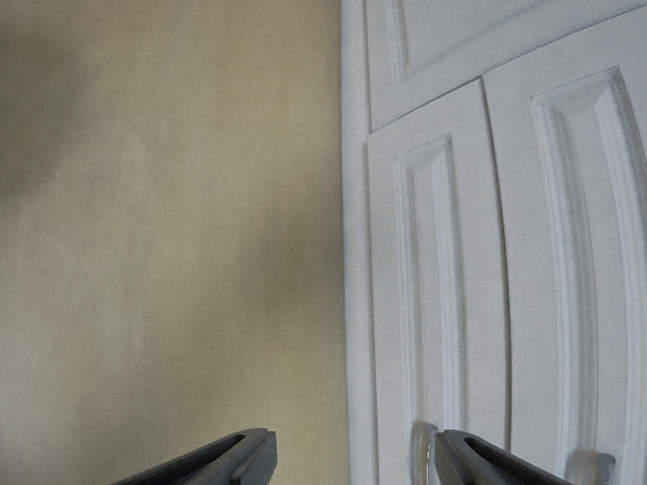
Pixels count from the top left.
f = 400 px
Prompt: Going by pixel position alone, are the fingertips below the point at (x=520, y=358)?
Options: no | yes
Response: yes

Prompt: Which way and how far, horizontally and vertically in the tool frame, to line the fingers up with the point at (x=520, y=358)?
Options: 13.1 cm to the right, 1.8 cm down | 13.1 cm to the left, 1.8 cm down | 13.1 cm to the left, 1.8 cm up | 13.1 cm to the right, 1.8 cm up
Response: 13.1 cm to the right, 1.8 cm down

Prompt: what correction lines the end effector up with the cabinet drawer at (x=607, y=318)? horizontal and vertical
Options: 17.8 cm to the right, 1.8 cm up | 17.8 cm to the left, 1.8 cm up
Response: 17.8 cm to the right, 1.8 cm up

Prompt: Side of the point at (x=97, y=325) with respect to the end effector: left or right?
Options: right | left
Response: left

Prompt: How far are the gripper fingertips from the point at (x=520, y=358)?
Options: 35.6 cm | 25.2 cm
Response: 25.2 cm

